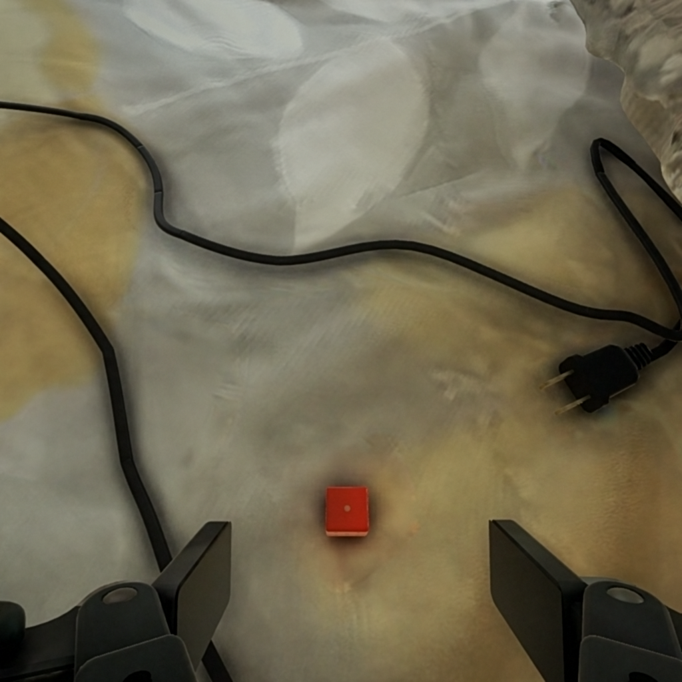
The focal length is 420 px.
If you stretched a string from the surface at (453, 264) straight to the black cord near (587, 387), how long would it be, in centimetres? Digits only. 8.5
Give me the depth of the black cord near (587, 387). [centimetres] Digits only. 18.3
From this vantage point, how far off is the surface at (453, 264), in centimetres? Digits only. 21.8
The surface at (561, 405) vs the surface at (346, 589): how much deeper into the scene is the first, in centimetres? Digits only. 4.0
